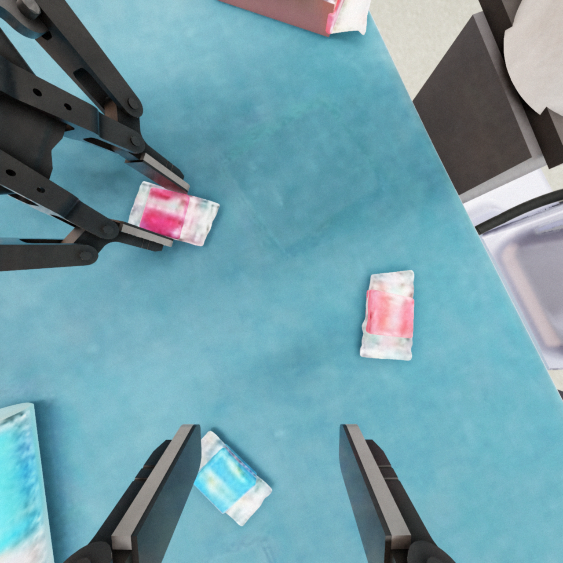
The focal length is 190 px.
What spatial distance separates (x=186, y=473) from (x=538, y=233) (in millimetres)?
470

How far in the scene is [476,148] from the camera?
8.12 inches

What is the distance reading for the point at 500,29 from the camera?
16.8 centimetres

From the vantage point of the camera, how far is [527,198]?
1.721 ft

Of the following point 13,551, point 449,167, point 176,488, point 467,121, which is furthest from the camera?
point 449,167

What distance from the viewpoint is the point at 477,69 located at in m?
0.184

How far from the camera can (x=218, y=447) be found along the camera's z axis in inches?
6.15

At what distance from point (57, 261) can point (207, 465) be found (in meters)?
0.173

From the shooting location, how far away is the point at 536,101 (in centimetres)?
16.0

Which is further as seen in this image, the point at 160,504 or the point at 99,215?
the point at 99,215

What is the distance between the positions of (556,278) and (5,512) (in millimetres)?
601

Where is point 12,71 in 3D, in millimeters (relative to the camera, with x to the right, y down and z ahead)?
(-105, -82, 76)

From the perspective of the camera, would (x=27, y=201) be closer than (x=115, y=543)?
No

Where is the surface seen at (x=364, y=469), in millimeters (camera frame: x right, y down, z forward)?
(28, 63, 65)

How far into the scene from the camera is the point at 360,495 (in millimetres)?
65

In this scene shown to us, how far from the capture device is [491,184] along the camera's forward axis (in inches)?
10.06

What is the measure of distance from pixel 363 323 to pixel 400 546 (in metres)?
0.121
